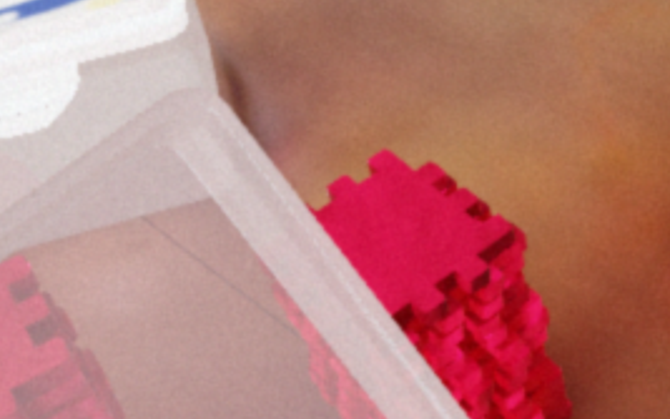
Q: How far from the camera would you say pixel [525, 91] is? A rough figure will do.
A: ~47 cm.
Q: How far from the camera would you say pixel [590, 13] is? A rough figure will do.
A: ~50 cm.
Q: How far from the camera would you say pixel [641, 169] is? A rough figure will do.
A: ~43 cm.
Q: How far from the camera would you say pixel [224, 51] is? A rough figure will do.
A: ~53 cm.
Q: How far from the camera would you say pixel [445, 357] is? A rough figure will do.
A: ~31 cm.
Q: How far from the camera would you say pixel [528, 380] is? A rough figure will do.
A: ~34 cm.
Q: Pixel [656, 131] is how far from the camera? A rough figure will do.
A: ~44 cm.
